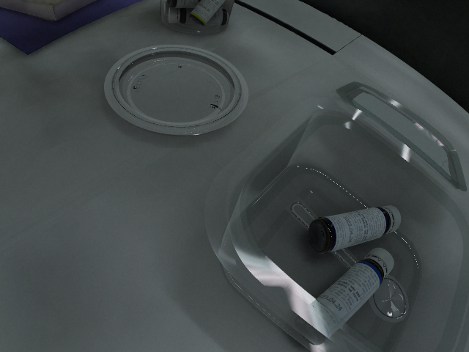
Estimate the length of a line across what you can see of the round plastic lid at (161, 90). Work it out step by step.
Physical size ≈ 13.2 cm
Edge pixels: (104, 90), (248, 90)
Apparent size = 248 − 104 = 144 px
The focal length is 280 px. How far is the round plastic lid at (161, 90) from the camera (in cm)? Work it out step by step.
Distance = focal length × physical size / apparent size = 280 × 13.2 / 144 = 25.7 cm
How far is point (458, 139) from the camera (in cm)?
30.9
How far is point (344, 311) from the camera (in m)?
0.129
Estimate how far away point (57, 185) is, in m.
0.183
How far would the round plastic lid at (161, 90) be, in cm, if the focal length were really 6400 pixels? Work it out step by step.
Distance = focal length × physical size / apparent size = 6400 × 13.2 / 144 = 586.7 cm
